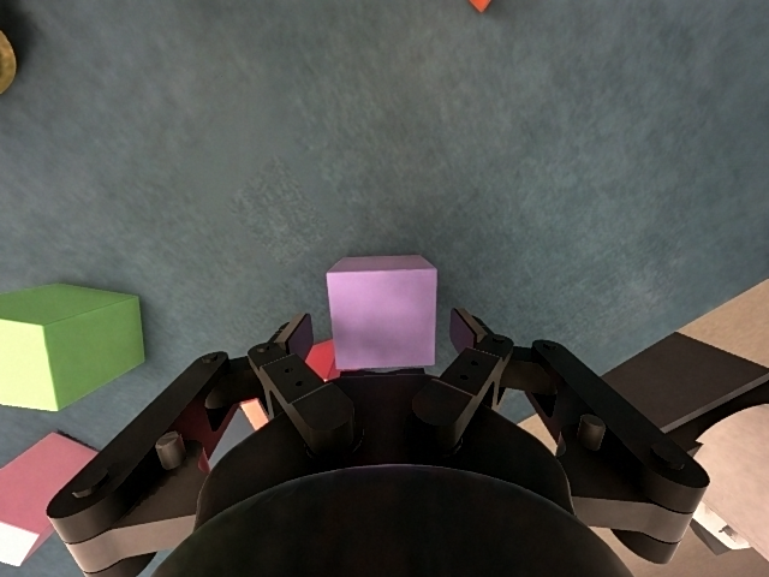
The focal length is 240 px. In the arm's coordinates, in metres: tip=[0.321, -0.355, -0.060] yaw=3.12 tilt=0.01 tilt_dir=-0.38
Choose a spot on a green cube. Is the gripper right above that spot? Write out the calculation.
Green cube: pixel (90, 346)
Going straight down, the gripper lands at: (381, 318)
Gap right in the picture ≈ -0.230 m
Gap up in the picture ≈ -0.027 m
Picture right, in the arm's axes = (cos(yaw), sin(yaw)) = (cos(3.12), sin(3.12)) = (-1.000, 0.022)
Picture up, in the arm's axes = (-sin(yaw), cos(yaw)) = (-0.022, -1.000)
Move = gap right · picture right + gap up · picture up = -0.230 · (-1.000, 0.022) + (-0.027) · (-0.022, -1.000) = (0.231, 0.022) m
Goal = tip + move = (0.321, -0.355) + (0.231, 0.022) = (0.552, -0.333) m
Length of the move = √(0.231² + 0.022²) = 0.232 m
Lined up (within 0.02 m)? 0.232 ≥ 0.02, so no
